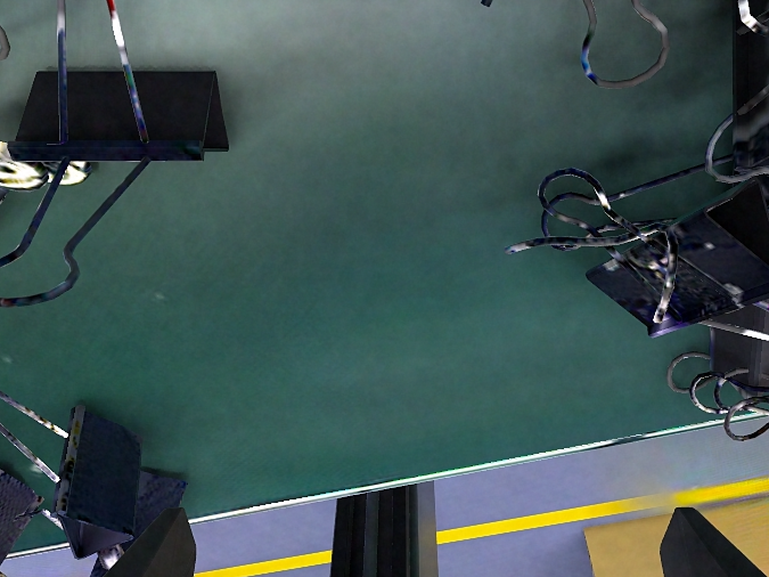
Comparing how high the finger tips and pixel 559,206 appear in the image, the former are lower.
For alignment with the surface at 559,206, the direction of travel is right.
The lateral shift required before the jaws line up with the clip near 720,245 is 8 cm to the right.
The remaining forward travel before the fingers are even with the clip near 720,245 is 8 cm.
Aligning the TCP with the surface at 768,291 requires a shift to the right.
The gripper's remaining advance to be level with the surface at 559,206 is 12 cm.
